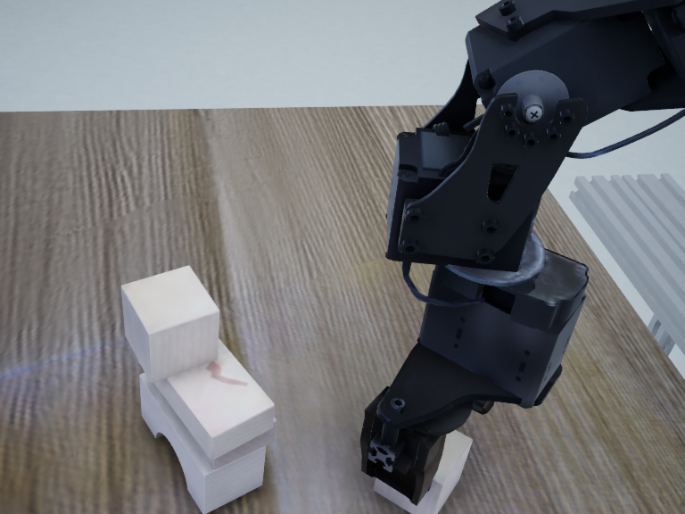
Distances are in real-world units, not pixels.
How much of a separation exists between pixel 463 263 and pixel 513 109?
62 millimetres

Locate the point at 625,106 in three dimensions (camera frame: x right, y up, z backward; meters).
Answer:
(0.078, 0.042, -0.224)

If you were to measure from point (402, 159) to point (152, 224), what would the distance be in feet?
0.905

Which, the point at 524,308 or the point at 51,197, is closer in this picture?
the point at 524,308

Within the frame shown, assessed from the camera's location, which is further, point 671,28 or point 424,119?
point 424,119

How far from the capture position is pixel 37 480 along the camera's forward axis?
0.348 m

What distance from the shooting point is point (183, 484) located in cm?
35.5

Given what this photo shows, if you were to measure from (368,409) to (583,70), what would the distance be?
0.458 feet

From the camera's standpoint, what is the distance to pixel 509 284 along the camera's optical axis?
10.25 inches

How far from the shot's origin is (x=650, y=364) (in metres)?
0.446

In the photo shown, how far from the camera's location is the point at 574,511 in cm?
36.7

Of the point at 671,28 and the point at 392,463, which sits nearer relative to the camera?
the point at 671,28

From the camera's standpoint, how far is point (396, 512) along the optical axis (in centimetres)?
35.6

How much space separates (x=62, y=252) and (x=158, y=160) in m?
0.109

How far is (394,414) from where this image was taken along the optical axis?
27.0 centimetres

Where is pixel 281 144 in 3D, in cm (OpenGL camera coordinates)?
(-4.4, 8.0, -57.6)

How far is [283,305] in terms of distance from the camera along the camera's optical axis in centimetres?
44.9
